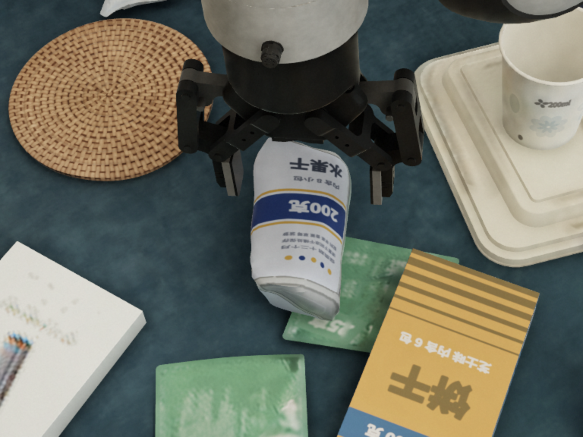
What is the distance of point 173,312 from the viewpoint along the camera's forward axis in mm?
807

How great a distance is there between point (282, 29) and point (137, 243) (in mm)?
298

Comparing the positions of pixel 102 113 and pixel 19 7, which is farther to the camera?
pixel 19 7

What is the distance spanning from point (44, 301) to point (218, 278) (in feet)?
0.390

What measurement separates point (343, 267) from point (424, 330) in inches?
3.58

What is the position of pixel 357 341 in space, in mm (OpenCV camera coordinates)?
(44, 82, 783)

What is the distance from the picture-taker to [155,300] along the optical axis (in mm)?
814

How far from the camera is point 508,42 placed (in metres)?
0.805

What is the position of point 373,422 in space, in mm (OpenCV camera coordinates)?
(49, 124, 716)

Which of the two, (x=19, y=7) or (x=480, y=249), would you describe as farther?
(x=19, y=7)

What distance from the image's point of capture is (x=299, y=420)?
752 mm

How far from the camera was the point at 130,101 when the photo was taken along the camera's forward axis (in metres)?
0.903

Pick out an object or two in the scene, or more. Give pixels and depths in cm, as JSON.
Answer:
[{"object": "coaster", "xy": [105, 113], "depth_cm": 89.8}]

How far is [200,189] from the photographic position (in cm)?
86.3

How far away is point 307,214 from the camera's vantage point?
0.777 meters

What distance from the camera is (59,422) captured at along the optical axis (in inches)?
29.65

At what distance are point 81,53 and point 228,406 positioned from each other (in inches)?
13.00

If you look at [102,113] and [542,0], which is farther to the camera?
[102,113]
